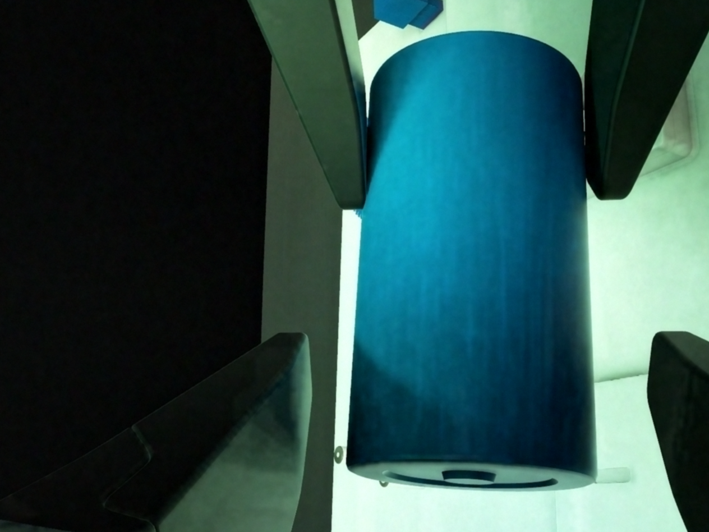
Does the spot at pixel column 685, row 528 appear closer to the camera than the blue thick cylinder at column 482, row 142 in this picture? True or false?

false

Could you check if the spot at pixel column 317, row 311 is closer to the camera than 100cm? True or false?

true

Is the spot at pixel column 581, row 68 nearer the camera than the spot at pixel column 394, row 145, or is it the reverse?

spot at pixel column 394, row 145

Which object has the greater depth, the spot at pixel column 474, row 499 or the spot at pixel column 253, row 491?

spot at pixel column 474, row 499

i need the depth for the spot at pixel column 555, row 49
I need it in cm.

11.5

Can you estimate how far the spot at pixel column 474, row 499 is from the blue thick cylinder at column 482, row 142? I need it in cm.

22.4

